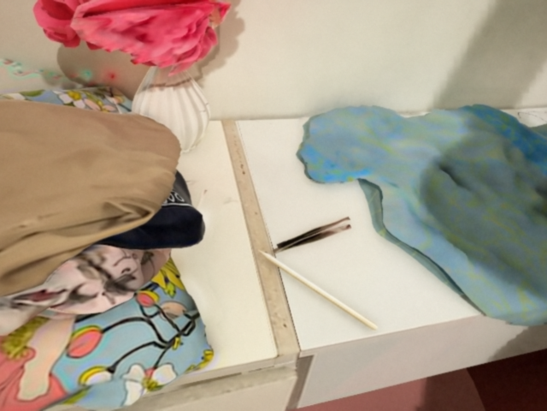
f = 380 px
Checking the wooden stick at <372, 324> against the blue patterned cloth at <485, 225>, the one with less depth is the wooden stick.
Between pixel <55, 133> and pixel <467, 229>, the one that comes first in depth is pixel <55, 133>.
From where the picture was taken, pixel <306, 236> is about 358 millimeters away.
